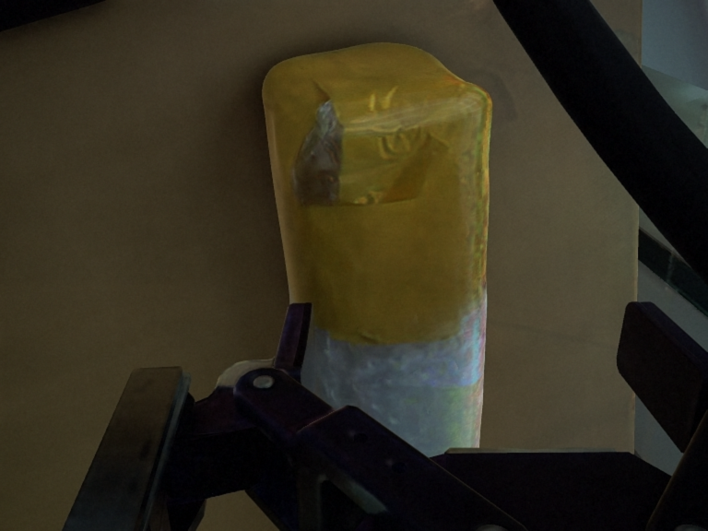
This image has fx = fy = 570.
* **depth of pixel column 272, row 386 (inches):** 4.4
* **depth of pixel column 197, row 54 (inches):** 7.2
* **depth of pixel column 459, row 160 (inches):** 6.2
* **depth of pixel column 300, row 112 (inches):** 6.0
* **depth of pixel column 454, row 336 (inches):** 7.6
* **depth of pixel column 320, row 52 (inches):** 7.6
